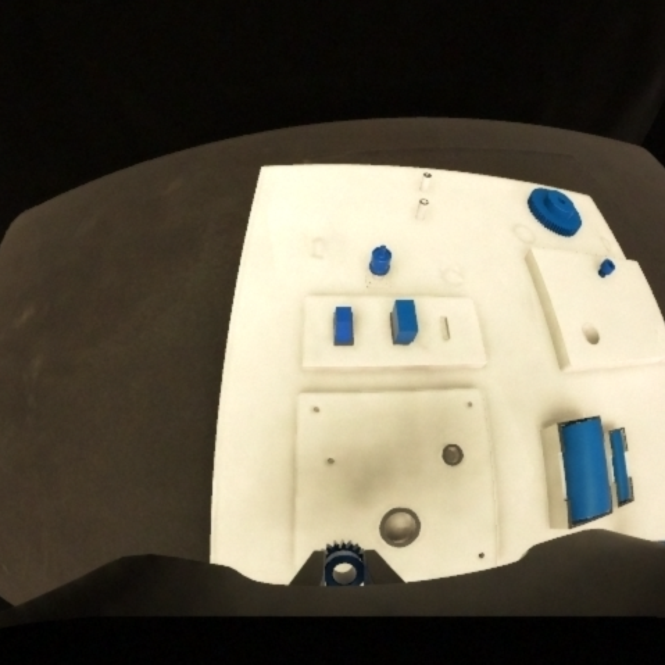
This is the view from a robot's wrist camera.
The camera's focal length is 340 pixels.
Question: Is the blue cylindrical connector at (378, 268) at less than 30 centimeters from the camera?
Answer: yes

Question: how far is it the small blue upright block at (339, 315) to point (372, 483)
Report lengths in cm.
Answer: 9.5

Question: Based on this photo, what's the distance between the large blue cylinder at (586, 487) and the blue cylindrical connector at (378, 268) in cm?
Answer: 19.1

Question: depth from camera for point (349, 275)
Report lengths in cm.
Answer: 23.7

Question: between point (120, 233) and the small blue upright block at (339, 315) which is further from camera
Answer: point (120, 233)

